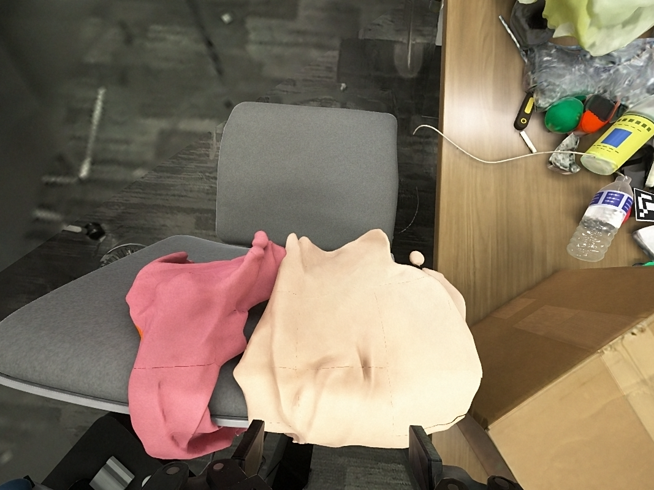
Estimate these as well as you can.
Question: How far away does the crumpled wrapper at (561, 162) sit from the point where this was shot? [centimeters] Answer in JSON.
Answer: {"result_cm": 57.0}

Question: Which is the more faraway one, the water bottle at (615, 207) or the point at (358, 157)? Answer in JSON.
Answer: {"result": "point at (358, 157)"}

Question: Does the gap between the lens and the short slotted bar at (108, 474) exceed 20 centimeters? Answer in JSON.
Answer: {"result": true}

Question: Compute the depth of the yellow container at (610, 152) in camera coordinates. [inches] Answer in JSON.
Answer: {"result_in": 20.4}

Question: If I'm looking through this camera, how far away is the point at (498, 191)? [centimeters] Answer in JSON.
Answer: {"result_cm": 58.8}

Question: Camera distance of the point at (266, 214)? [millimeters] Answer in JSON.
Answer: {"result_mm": 770}

